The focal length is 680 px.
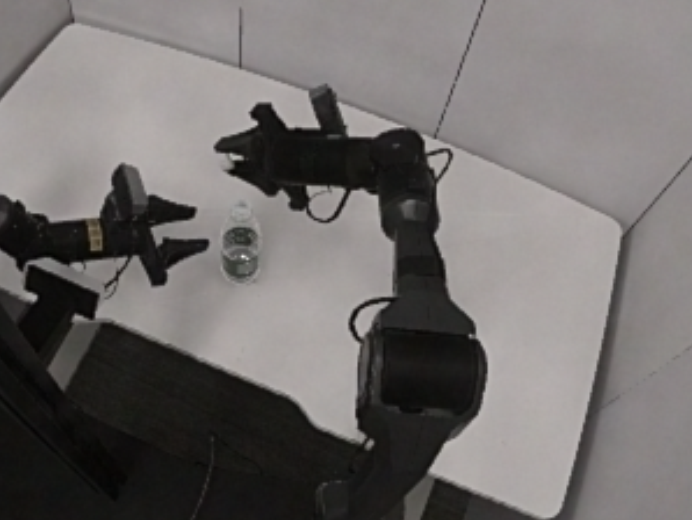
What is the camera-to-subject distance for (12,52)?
120.9 cm

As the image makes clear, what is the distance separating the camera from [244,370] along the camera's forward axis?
3.218ft

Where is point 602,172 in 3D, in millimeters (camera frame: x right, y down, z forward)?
(468, -169, 1178)

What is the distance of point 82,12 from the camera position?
132.9 cm

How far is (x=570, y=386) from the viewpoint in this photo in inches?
41.26

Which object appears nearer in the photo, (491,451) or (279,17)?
(491,451)

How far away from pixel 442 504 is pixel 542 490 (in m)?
0.74

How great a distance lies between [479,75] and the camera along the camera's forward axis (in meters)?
1.12

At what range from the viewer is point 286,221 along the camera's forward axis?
1.12 meters

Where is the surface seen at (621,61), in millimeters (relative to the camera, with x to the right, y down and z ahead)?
(430, -320, 979)

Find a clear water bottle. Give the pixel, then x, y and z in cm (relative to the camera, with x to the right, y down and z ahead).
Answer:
(242, 235), at (-14.4, -3.5, 93.9)

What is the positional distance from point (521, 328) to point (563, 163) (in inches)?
13.08

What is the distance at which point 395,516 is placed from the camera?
69.2cm

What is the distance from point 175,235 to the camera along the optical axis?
1.08m

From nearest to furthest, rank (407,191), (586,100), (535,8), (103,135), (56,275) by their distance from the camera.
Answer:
(56,275), (407,191), (535,8), (586,100), (103,135)

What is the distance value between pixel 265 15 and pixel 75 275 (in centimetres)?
80.3

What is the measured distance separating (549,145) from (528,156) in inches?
2.15

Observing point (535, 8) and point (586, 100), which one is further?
point (586, 100)
